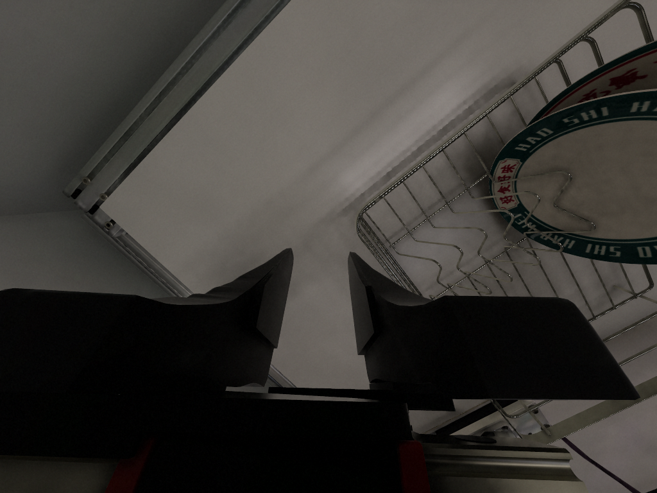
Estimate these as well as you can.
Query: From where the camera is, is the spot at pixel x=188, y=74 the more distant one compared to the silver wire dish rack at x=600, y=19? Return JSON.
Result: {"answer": true}
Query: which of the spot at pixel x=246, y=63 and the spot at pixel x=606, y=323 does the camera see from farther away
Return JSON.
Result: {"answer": "spot at pixel x=606, y=323"}
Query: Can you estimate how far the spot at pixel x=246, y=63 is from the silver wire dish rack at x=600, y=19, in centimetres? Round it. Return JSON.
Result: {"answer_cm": 32}
